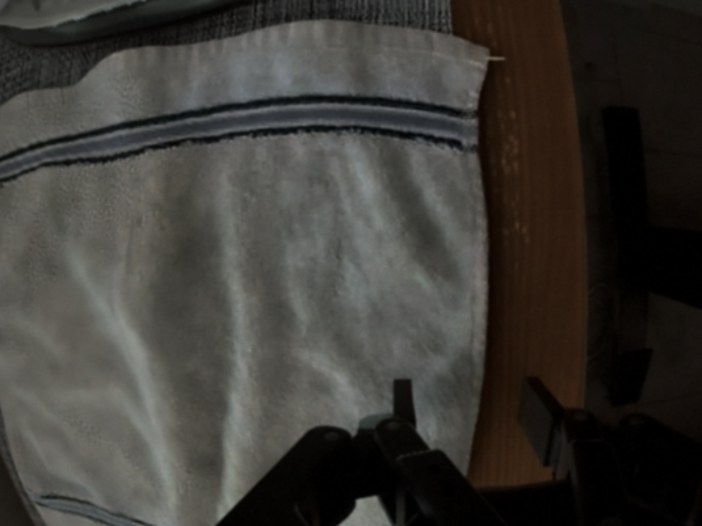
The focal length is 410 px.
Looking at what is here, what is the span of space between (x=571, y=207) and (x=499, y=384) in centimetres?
8.9

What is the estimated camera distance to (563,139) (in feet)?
0.534

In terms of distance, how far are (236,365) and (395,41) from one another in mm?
160

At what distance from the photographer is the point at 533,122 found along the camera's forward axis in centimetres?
16.4

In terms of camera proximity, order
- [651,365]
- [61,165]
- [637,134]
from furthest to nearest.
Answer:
[651,365]
[637,134]
[61,165]

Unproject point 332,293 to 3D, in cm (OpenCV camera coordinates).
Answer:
(-0.8, 1.3, 17.6)

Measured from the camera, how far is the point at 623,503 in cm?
6.1

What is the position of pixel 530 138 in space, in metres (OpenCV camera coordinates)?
(0.077, -0.057, 0.164)

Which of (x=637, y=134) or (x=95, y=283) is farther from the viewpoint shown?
(x=637, y=134)

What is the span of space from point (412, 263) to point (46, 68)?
24.2cm

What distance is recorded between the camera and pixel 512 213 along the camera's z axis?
0.555 ft

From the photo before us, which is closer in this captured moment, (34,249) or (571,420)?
(571,420)

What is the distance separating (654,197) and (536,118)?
0.807 m

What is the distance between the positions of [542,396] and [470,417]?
0.043m

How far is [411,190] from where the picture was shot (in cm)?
16.7

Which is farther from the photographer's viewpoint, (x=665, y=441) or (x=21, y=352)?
(x=21, y=352)

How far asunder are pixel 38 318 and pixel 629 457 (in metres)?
0.286

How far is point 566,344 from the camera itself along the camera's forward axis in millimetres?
172

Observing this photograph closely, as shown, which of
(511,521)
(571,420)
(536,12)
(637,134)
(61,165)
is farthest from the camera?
(637,134)

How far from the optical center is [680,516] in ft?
0.244

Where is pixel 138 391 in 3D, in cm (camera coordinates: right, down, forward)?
(-11.1, 6.2, 18.7)

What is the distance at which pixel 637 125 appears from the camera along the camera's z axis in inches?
24.45

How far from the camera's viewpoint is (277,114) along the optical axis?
171 mm
